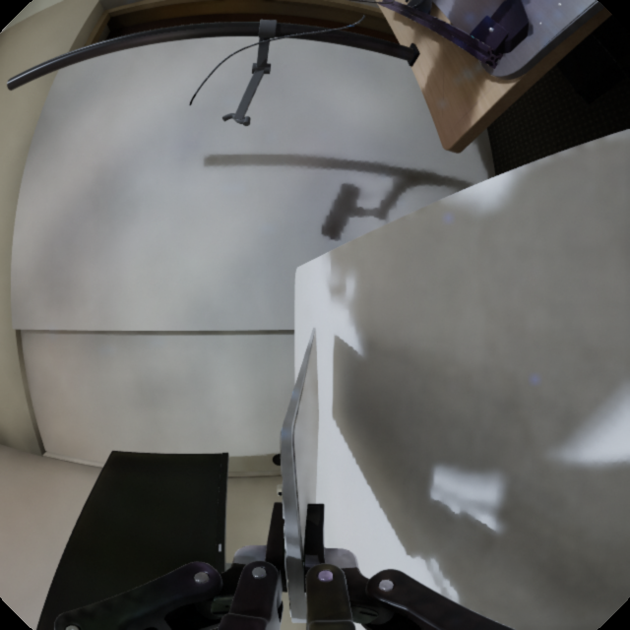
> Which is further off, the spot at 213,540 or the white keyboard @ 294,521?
The spot at 213,540
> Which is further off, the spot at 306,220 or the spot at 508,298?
The spot at 306,220
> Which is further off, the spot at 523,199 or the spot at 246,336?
The spot at 246,336
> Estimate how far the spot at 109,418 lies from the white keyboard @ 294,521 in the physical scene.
116.3 cm
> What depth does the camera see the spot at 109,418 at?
87.3 cm
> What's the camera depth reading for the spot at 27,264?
70.8 cm
